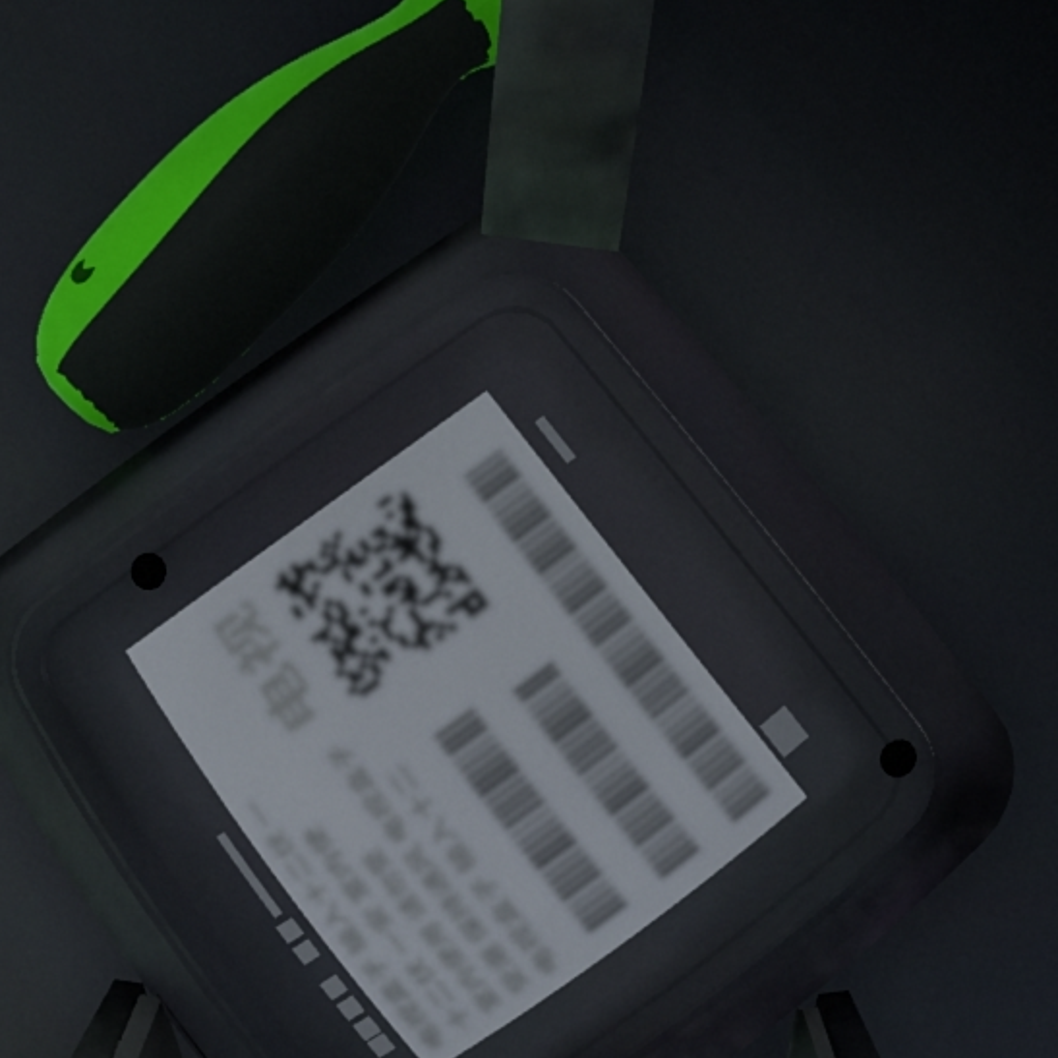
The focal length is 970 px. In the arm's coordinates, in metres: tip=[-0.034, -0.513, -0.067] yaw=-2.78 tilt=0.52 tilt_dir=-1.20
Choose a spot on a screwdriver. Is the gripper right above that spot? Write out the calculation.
Screwdriver: at (198, 215)
Spot straight below the gripper: (478, 1041)
Gap right in the image ≈ -0.037 m
Gap up in the image ≈ 0.108 m
Image right, in the arm's axes = (cos(yaw), sin(yaw)) = (cos(-2.78), sin(-2.78)) = (-0.935, -0.354)
Image up, in the arm's axes = (-sin(yaw), cos(yaw)) = (0.354, -0.935)
Move = gap right · image right + gap up · image up = -0.037 · (-0.935, -0.354) + 0.108 · (0.354, -0.935) = (0.073, -0.088) m
New position = tip + move = (-0.034, -0.513) + (0.073, -0.088) = (0.039, -0.601) m
Distance to move = √(0.073² + (-0.088)²) = 0.114 m
Lined up (within 0.02 m)? 0.114 ≥ 0.02, so no
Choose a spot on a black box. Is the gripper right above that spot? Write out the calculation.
Black box: at (507, 501)
Spot straight below the gripper: (478, 1041)
Gap right in the image ≈ 0.004 m
Gap up in the image ≈ 0.069 m
Image right, in the arm's axes = (cos(yaw), sin(yaw)) = (cos(-2.78), sin(-2.78)) = (-0.935, -0.354)
Image up, in the arm's axes = (-sin(yaw), cos(yaw)) = (0.354, -0.935)
Move = gap right · image right + gap up · image up = 0.004 · (-0.935, -0.354) + 0.069 · (0.354, -0.935) = (0.021, -0.066) m
New position = tip + move = (-0.034, -0.513) + (0.021, -0.066) = (-0.013, -0.579) m
Distance to move = √(0.021² + (-0.066)²) = 0.069 m
Lined up (within 0.02 m)? 0.069 ≥ 0.02, so no
